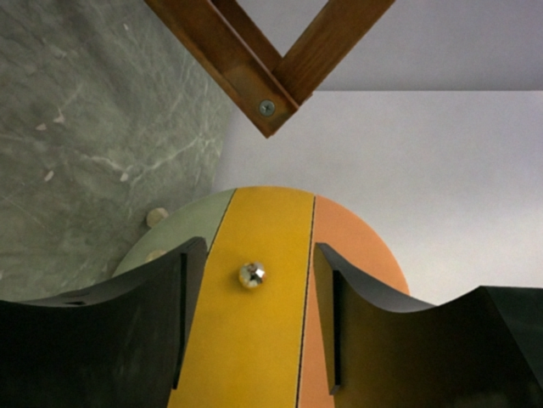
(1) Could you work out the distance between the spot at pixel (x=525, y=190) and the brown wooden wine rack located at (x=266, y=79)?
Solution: 565 mm.
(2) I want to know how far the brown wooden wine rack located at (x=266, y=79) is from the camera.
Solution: 127 mm.
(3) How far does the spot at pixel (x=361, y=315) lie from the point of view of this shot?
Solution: 78 mm.
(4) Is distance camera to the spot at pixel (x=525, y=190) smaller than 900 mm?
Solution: Yes.
